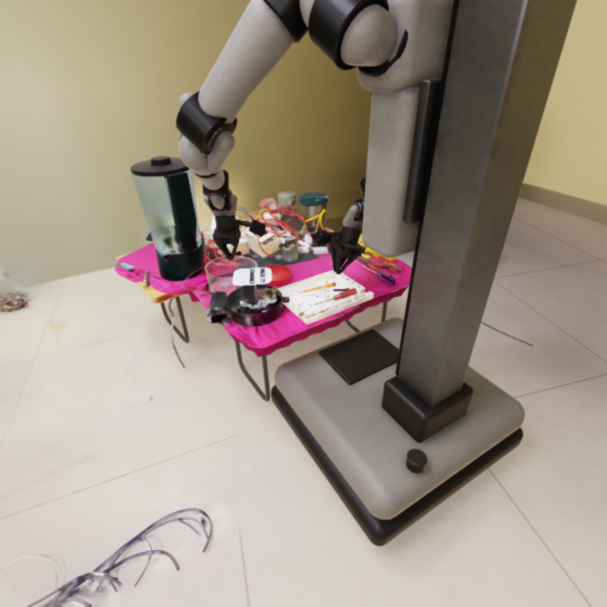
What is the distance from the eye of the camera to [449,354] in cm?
72.3

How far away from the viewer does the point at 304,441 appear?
37.59 inches

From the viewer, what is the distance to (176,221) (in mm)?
1088

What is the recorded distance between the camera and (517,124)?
0.510m

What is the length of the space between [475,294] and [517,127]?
0.892 feet

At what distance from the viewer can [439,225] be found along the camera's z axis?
0.622 metres

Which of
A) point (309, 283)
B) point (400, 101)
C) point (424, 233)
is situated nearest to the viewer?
point (400, 101)

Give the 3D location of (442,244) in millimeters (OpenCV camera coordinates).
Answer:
(231, -99, 628)

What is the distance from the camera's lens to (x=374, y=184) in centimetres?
67.8

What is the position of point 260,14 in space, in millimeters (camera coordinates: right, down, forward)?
(-61, -406, 531)

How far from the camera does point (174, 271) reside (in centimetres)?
118.0

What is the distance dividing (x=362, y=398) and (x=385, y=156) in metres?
0.564

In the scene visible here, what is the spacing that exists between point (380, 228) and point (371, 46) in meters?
0.287

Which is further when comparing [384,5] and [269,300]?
[269,300]

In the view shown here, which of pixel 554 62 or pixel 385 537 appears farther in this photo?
pixel 385 537

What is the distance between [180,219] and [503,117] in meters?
0.852

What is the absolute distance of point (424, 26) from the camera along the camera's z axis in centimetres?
52.7
